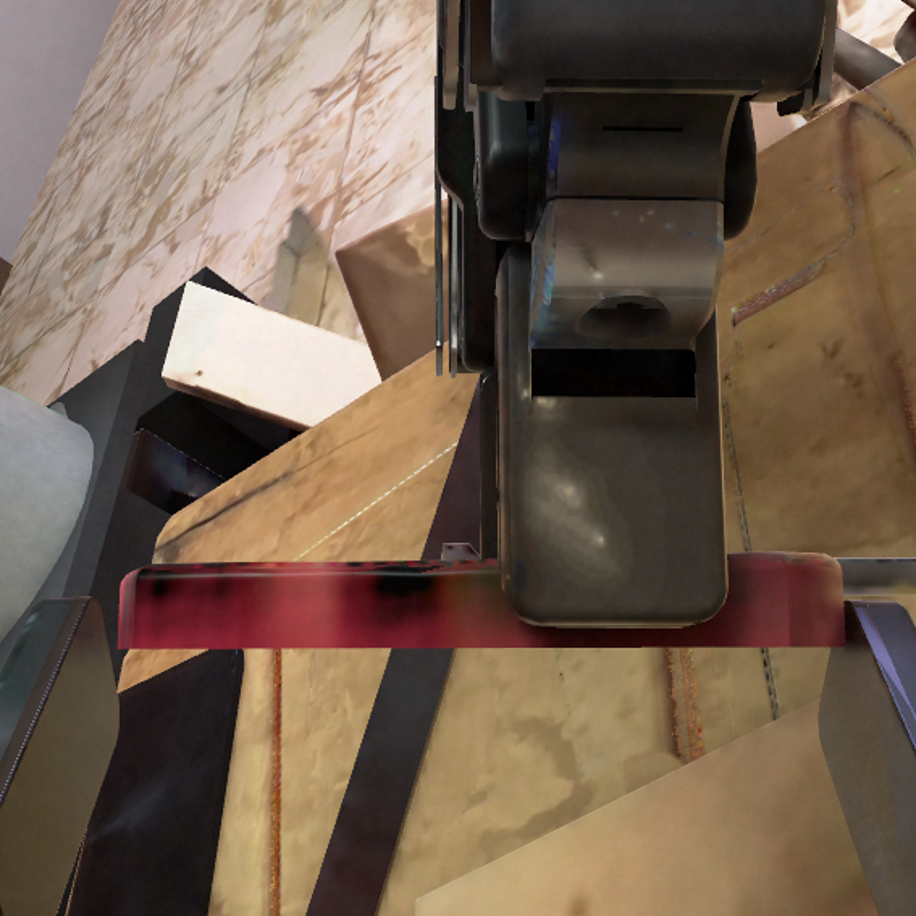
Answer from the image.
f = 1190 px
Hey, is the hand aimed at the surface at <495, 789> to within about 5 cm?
no
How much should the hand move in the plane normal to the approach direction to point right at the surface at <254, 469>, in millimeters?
left by 81 and down by 151
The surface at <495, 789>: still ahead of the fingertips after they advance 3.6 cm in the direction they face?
yes
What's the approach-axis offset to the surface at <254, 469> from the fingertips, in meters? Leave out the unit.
0.270
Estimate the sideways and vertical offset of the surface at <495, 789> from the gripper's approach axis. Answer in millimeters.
right by 7 and down by 127
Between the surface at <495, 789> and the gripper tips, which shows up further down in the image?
the surface at <495, 789>
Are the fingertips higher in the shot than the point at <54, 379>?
no
